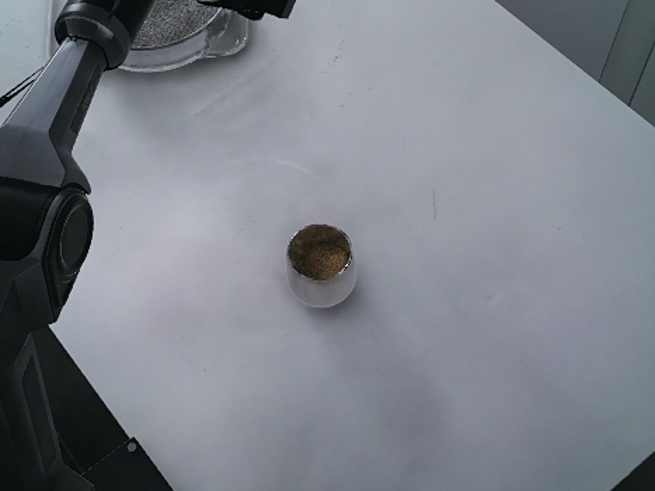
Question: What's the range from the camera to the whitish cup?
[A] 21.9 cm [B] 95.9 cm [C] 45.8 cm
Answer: B

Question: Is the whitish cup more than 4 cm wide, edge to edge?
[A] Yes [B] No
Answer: A

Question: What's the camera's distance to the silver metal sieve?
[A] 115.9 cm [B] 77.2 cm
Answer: A

